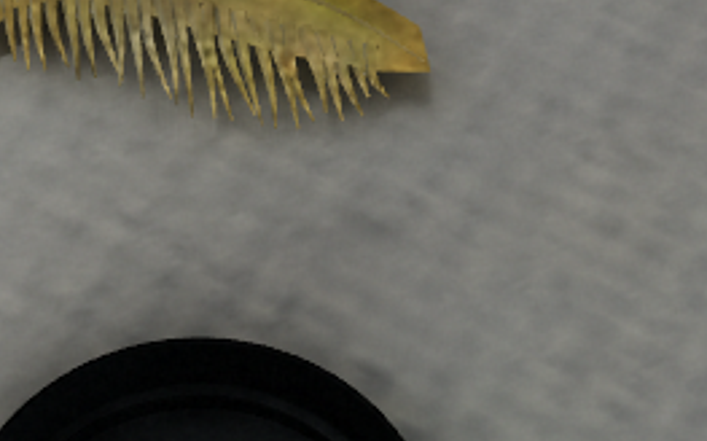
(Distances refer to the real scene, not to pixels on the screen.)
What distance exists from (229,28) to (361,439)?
0.101 m

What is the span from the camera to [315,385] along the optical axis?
0.299 m

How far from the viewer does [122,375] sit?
300 millimetres

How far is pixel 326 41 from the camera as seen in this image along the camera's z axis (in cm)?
35.5

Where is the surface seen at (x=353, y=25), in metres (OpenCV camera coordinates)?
(0.000, -0.041, 0.357)

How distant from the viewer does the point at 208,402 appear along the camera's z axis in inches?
12.07

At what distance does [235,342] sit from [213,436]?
0.065 feet

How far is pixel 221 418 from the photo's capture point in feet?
1.009

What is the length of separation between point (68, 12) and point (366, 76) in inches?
2.55

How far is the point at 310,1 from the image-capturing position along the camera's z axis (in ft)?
1.180

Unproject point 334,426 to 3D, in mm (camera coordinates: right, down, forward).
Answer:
(-3, 38, 303)

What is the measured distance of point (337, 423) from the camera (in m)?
0.302

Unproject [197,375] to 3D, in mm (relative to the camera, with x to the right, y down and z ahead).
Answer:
(-29, 28, 305)

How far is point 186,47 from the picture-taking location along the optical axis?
13.93 inches

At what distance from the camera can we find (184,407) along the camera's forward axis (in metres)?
0.308
